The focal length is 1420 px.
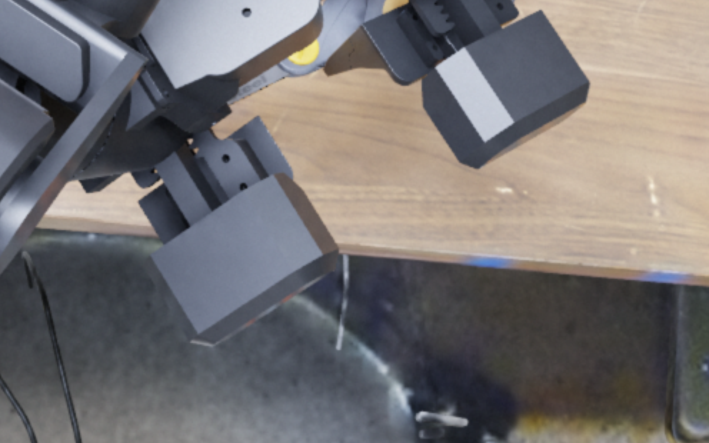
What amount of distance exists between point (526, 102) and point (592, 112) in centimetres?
26.0

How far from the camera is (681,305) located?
1705 mm

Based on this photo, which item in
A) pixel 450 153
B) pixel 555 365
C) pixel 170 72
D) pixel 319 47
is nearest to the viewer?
pixel 170 72

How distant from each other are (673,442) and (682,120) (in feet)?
3.116

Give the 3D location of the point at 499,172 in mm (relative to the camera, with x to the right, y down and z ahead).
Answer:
(77, -26, 753)

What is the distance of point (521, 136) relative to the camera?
524 millimetres

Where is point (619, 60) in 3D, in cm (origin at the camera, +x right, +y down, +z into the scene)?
(14.6, -8.8, 78.9)

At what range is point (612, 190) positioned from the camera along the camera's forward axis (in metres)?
0.768

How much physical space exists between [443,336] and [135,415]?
369mm

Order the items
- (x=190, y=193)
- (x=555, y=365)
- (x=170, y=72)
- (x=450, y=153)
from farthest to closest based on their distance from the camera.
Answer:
(x=555, y=365) → (x=450, y=153) → (x=190, y=193) → (x=170, y=72)

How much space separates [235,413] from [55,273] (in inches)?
9.90

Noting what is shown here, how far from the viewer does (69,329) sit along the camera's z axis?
1.537 meters

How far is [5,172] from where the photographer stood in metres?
0.332

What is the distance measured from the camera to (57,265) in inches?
61.06

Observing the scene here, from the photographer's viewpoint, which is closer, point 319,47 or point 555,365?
point 319,47

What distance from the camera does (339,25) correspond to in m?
0.614

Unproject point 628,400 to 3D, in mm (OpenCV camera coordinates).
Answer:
(324, 213, 1688)

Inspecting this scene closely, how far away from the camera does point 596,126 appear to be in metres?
0.775

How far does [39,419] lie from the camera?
1.505 m

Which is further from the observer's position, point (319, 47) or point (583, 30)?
point (583, 30)

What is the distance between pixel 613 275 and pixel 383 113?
0.155 meters

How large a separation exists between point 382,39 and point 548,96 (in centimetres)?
6.8

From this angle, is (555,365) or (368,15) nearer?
(368,15)
